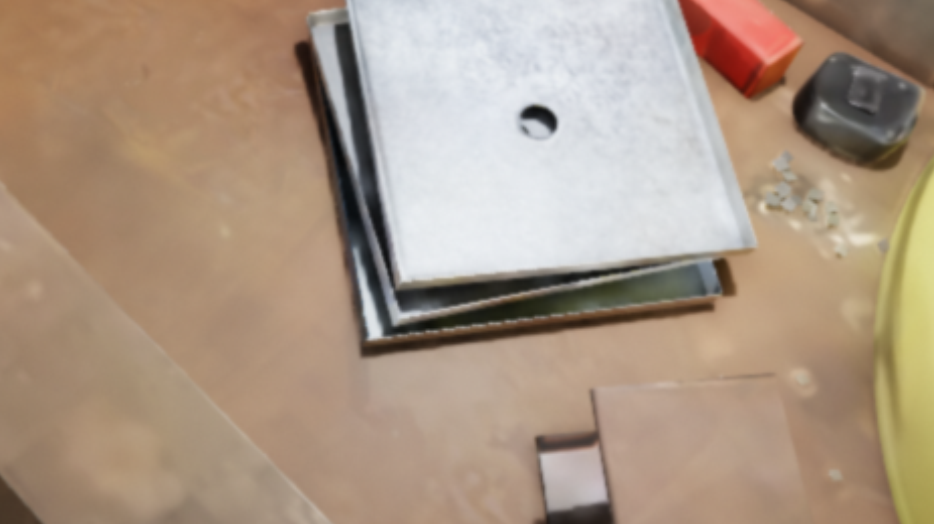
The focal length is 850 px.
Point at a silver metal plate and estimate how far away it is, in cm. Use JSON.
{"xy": [450, 206], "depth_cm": 53.2}
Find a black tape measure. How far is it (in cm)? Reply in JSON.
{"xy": [878, 125], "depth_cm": 58.9}
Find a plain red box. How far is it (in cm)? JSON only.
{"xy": [709, 9], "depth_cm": 60.2}
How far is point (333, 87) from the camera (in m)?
0.57
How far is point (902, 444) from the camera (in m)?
0.52
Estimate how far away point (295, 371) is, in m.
0.52
